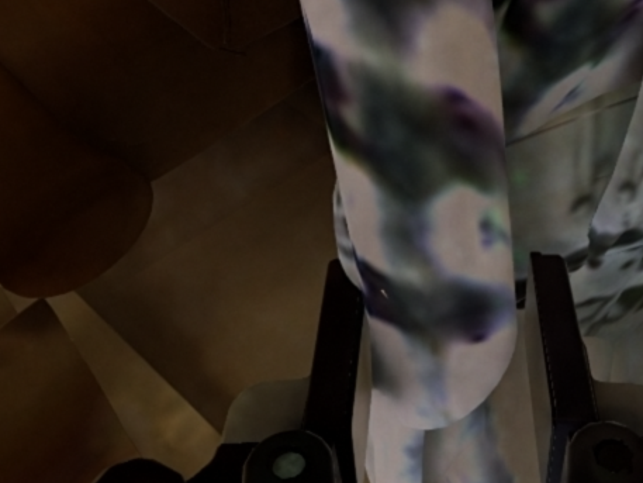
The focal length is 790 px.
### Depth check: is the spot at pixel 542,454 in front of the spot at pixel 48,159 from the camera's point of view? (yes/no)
Yes.

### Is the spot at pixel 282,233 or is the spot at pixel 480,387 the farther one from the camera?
The spot at pixel 282,233.

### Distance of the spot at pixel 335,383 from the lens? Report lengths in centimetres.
Around 12.2 centimetres.

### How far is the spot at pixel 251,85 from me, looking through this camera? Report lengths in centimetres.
Around 96.4 centimetres.

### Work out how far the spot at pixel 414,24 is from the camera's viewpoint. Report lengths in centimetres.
Around 9.5 centimetres.

